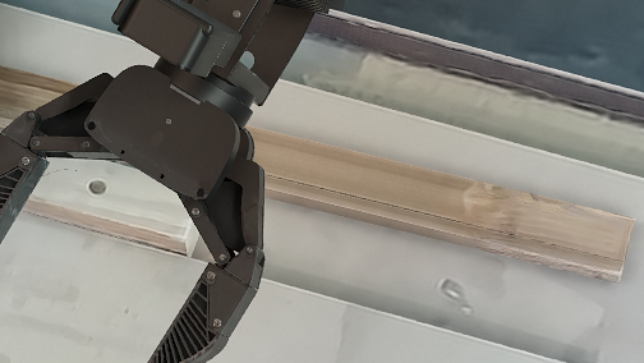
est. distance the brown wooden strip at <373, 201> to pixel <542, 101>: 0.14 metres
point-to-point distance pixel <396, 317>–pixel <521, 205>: 0.10 metres
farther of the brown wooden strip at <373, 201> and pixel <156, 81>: the brown wooden strip at <373, 201>
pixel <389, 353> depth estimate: 1.58 metres
